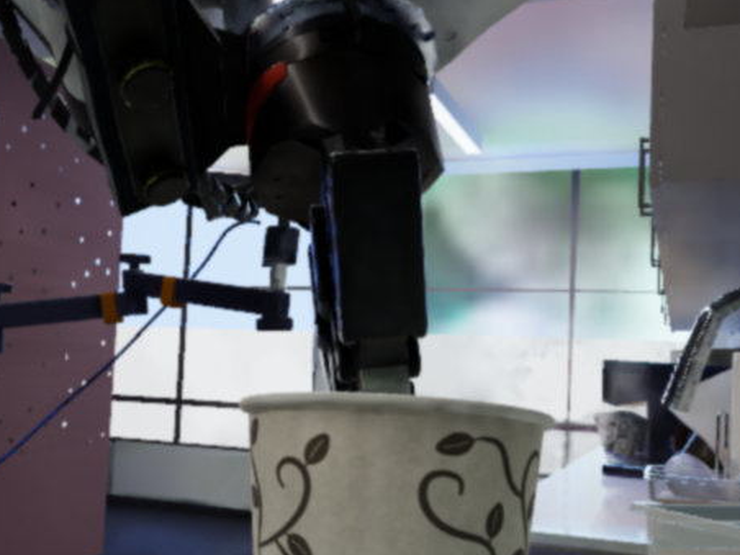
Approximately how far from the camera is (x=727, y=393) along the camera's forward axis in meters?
1.80

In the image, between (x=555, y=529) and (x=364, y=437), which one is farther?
(x=555, y=529)

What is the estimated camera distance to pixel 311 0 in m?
0.35

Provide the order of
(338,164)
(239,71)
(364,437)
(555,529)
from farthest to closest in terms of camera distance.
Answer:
(555,529)
(239,71)
(338,164)
(364,437)

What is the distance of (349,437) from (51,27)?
0.975ft

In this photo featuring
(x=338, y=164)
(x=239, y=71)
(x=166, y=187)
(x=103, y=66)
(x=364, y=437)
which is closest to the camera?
(x=364, y=437)

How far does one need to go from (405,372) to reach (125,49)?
152 mm

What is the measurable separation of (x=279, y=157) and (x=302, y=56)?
3.9 cm

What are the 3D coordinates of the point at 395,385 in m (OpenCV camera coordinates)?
(0.008, 0.034, 0.284)

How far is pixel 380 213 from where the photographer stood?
0.28 meters

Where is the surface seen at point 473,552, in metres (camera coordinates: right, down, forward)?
(0.025, 0.067, 0.220)

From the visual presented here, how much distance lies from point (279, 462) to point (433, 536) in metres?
0.04

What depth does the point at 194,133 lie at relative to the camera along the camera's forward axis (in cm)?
38.7

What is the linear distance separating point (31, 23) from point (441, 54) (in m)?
0.26

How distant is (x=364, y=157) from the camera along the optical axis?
0.906ft

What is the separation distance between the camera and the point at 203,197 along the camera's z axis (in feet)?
1.50

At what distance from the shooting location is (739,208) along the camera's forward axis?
1.94m

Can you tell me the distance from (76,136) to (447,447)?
42.1cm

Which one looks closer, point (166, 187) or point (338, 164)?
point (338, 164)

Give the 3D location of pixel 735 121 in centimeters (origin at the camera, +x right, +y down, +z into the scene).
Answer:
(64.5, -27.4, 169.0)

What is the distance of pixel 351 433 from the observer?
0.720ft

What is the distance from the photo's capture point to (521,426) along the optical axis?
0.23m

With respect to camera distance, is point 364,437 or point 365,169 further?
point 365,169
